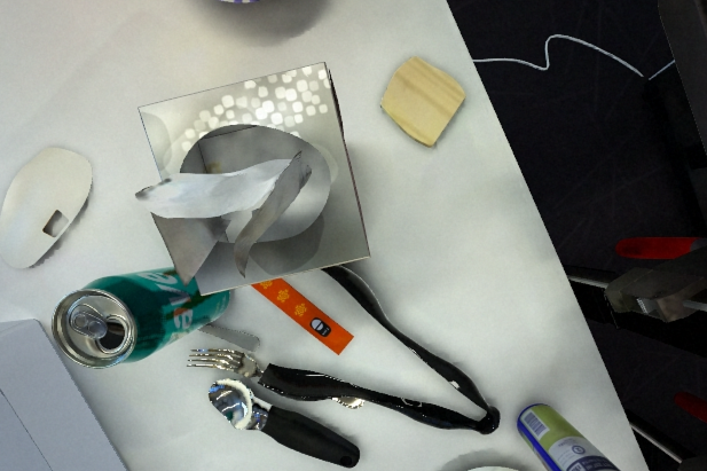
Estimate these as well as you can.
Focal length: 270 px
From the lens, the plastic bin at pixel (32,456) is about 25.0 cm away.
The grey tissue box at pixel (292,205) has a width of 10.1 cm.
